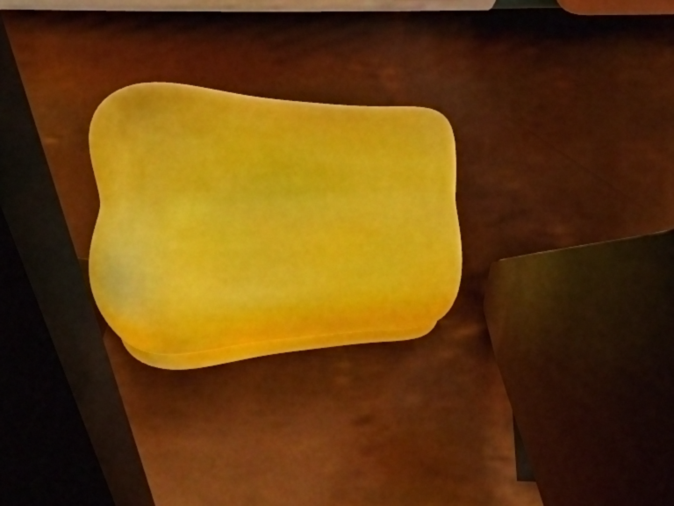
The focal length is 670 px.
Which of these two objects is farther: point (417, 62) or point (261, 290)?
point (417, 62)

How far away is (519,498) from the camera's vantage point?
0.128m

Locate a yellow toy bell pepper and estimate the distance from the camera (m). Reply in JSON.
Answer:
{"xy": [186, 208], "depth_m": 0.093}

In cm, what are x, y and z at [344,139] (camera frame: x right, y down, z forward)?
(0.1, -1.7, 9.9)

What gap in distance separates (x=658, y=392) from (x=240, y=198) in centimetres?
5.8

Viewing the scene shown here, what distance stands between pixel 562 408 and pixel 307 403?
0.179 ft

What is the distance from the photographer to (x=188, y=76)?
0.459 feet

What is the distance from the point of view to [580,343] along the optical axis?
83mm

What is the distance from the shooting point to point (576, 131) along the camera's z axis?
0.140 meters

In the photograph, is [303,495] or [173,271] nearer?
[173,271]

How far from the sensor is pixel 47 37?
14.1cm

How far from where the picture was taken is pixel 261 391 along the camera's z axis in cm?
13.0

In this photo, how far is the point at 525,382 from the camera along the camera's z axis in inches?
4.12

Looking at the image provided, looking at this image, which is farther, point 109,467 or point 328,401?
point 328,401

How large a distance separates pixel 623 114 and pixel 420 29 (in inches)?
1.83

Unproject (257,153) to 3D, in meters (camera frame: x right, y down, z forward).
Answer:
(-0.011, -0.014, 0.096)

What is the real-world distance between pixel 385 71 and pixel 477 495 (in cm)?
8.7

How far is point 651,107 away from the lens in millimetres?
141
